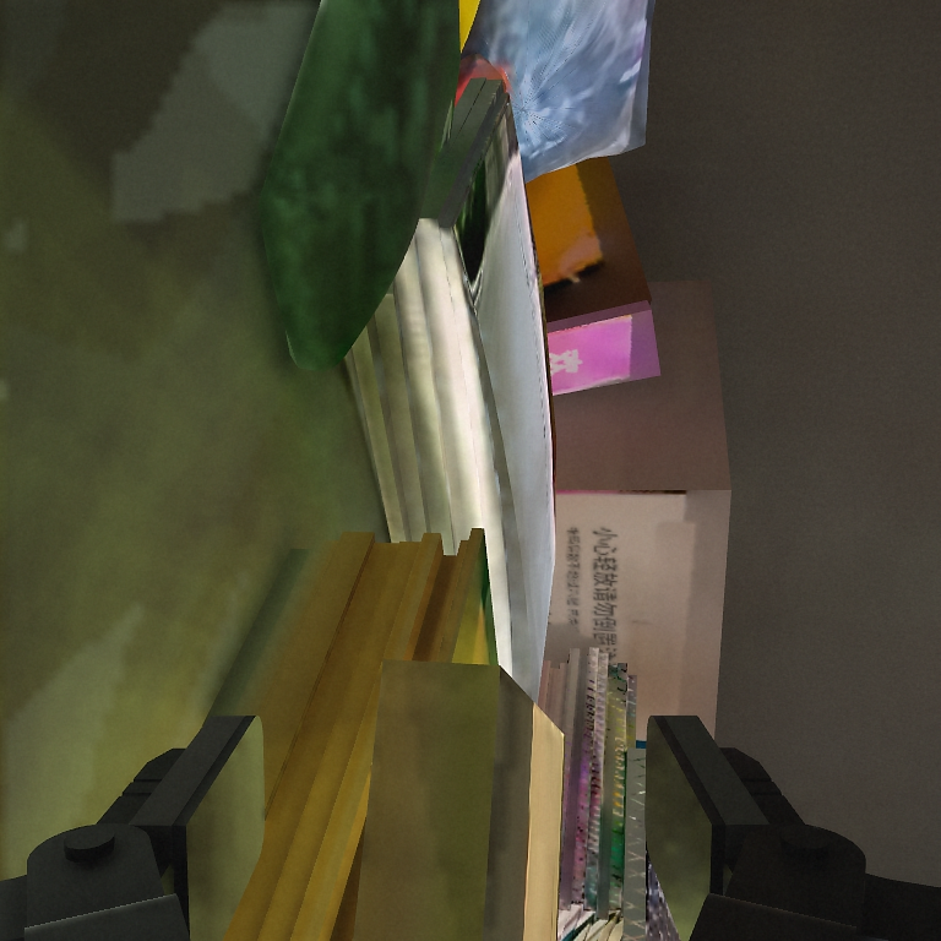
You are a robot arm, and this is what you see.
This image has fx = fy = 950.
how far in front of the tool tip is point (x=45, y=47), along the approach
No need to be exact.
0.02 m

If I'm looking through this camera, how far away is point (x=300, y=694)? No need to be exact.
0.21 m

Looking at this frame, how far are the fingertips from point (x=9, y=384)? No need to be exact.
0.09 m

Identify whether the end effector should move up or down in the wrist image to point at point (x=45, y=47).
Up

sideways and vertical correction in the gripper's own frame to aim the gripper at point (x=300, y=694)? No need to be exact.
Left 0.04 m / down 0.01 m

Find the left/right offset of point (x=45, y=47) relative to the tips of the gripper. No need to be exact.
Left 0.07 m

